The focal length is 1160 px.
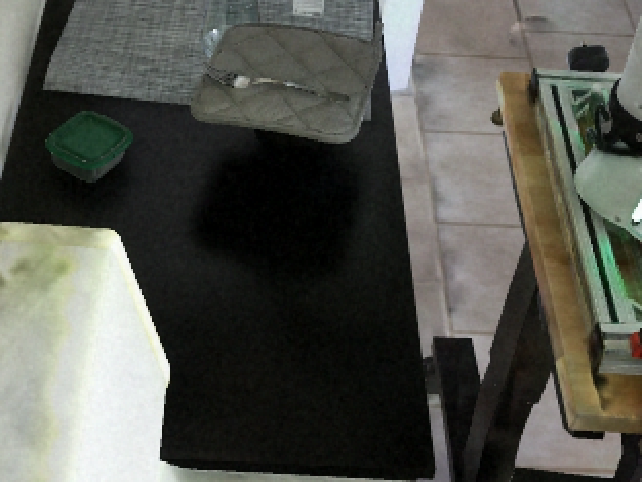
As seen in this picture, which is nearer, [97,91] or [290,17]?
[97,91]

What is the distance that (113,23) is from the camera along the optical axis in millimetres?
1661

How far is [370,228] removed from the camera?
1410 mm

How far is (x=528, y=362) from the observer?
1594 mm

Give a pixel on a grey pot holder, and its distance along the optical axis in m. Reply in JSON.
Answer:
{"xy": [241, 46], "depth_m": 1.458}

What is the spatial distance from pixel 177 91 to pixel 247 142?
5.47 inches

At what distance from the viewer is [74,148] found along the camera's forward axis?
141.0cm

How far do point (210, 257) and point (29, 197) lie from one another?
240 mm

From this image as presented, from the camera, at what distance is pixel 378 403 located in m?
1.227

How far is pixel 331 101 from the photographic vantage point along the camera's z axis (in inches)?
54.56

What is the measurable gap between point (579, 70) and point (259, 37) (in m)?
0.469

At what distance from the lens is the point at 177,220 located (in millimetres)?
1389

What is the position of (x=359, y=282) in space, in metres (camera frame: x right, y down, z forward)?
(0.044, 0.047, 1.346)

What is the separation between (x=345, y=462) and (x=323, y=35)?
572 mm

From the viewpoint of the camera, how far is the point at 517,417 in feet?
5.526

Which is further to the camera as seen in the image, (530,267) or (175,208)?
(530,267)

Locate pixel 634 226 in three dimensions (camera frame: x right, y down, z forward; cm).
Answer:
(37.1, -1.8, 139.7)

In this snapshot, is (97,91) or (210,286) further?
(97,91)
